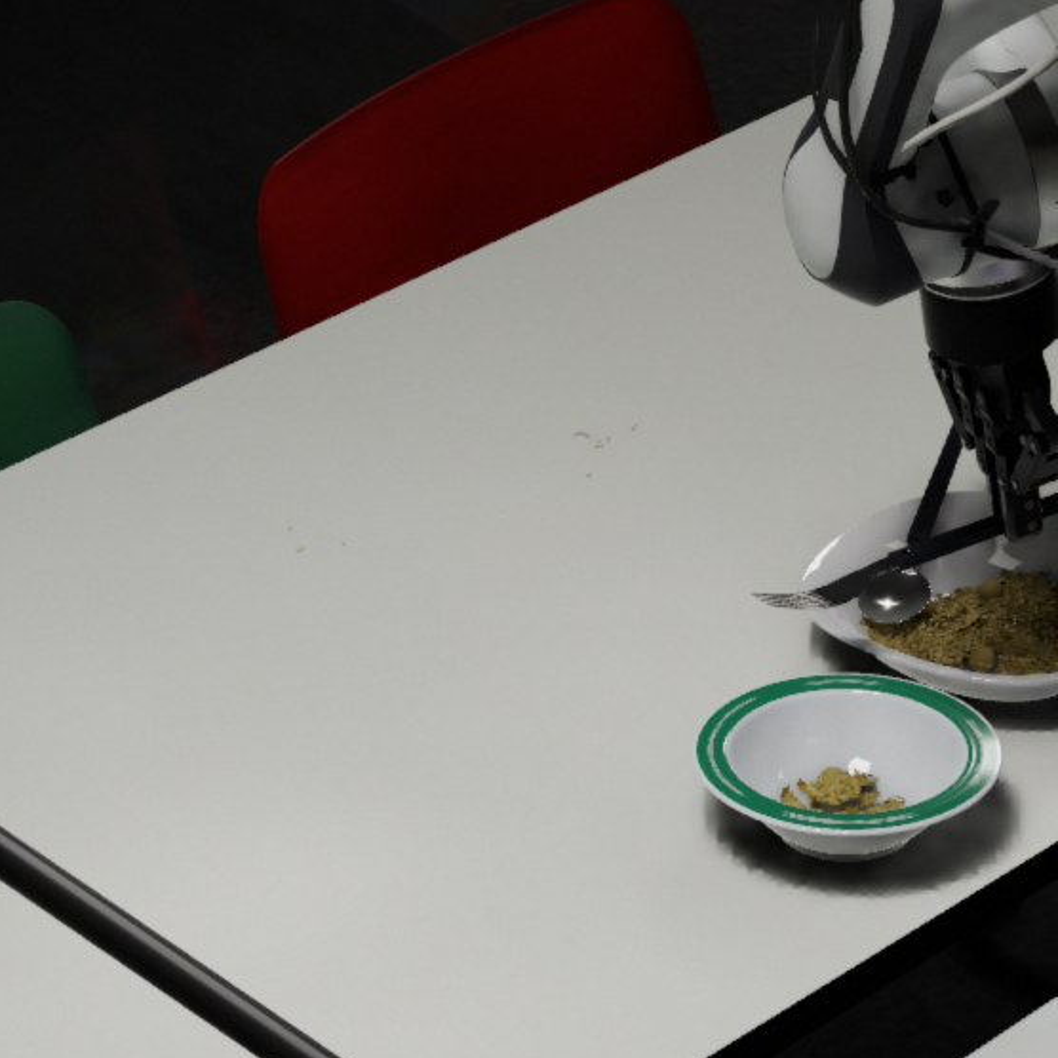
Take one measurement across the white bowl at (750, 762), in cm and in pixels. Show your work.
Physical size ≈ 16.3 cm
Edges: (695, 767), (1000, 767)
Size in the image = 1000 - 695 = 305 px
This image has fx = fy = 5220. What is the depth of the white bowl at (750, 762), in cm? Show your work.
Depth = focal length × physical size / size in the image = 5220 × 16.3 / 305 = 279.0 cm
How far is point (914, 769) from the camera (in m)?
2.85
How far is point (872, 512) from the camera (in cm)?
313.5
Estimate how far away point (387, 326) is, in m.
3.37
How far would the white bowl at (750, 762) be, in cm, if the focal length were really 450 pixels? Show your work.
Depth = focal length × physical size / size in the image = 450 × 16.3 / 305 = 24.0 cm
